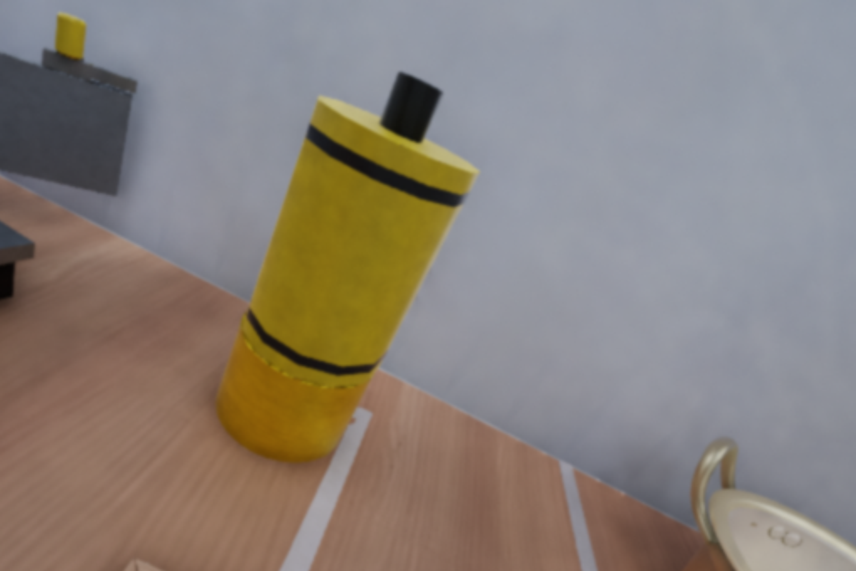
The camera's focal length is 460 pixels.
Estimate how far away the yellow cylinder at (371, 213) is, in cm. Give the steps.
True span ≈ 14.3 cm
Edges: (316, 382), (417, 77)
Span in the image = √((417 − 316)² + (382 − 77)²) = 321 px
Depth = focal length × true span ÷ span in the image = 460 × 14.3 ÷ 321 = 20.5 cm
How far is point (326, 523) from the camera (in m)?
0.233
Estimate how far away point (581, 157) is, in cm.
28.6
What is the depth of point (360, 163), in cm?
18.1
